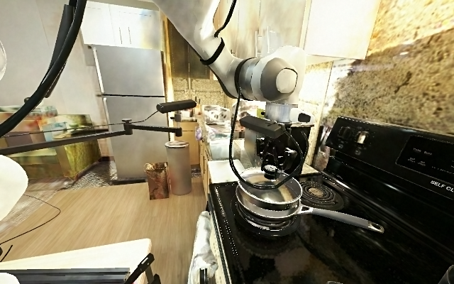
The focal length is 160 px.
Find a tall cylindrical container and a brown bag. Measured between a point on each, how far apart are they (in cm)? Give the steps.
Tall cylindrical container: at (175, 154), depth ≈ 180.6 cm
Brown bag: at (157, 170), depth ≈ 182.8 cm
Gap in the image plane ≈ 28.4 cm
Depth gap = 182.8 − 180.6 = 2.2 cm
Distance = √(gap in the image plane² + depth gap²) = √(28.4² + 2.2²) = 28.5 cm
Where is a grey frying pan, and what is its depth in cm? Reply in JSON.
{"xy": [295, 212], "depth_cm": 46.0}
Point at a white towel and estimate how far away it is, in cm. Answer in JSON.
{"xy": [205, 254], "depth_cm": 44.0}
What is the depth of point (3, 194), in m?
0.20
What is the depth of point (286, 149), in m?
0.44
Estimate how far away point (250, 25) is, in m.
1.02
